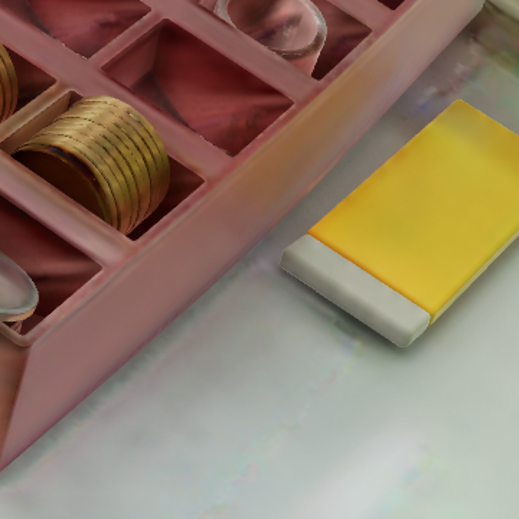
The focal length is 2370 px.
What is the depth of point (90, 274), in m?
0.34
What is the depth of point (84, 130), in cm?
35.0
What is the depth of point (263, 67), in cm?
37.8
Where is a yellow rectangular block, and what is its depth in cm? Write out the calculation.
Location: (375, 274)
Edges: (377, 169), (481, 273)
Size in the image = sqrt((481 - 377)^2 + (273 - 169)^2) = 147 px
True size: about 2.6 cm
Depth = focal length * true size / size in the image = 2370 * 2.6 / 147 = 41.9 cm
